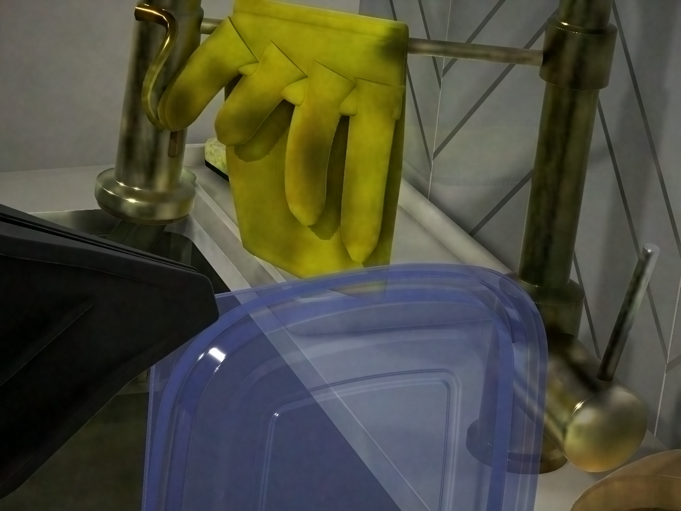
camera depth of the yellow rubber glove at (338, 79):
87.2 centimeters
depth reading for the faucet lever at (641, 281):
84.4 centimeters
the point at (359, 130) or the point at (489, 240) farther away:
the point at (489, 240)
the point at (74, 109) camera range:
125.9 centimeters
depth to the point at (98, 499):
128.0 centimeters
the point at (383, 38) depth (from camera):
87.3 centimeters
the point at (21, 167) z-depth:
126.0 centimeters
